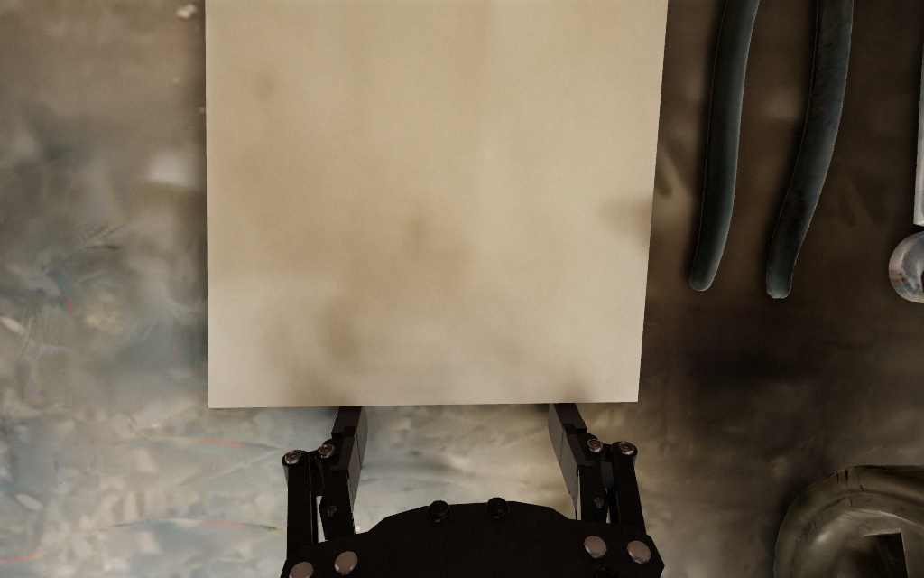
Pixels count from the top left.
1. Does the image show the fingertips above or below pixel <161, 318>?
In the image, the fingertips are below pixel <161, 318>.
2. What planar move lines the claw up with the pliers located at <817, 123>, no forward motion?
Approximately 14.0 cm to the right and 10.2 cm up.
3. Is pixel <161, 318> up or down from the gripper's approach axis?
In gripper coordinates, the vertical direction toward pixel <161, 318> is up.
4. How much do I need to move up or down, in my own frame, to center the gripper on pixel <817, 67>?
Approximately 12.2 cm up.
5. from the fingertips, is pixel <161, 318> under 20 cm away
Yes
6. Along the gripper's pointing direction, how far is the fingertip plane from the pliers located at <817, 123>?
Roughly 3.6 cm.
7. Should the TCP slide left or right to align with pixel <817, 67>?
Confirmed: right.
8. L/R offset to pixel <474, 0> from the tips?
From here, 0.8 cm to the right.
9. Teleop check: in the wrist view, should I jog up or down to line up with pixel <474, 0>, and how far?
You need 14.1 cm up.
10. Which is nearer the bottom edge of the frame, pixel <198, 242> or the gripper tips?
The gripper tips are nearer the bottom of the frame than pixel <198, 242>.
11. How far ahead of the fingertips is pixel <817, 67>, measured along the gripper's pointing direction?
4.6 cm along the approach axis.
